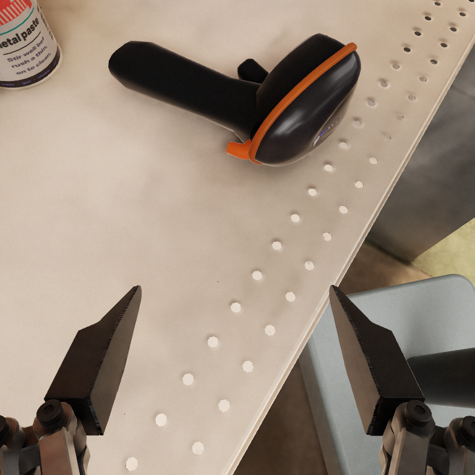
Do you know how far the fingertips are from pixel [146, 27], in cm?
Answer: About 28 cm.
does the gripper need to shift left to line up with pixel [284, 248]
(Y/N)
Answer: N.
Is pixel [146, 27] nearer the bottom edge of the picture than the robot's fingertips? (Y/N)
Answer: N.
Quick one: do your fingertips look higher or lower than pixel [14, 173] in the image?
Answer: Lower.
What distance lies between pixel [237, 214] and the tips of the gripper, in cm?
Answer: About 10 cm.
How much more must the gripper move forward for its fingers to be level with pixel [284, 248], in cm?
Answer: About 8 cm.
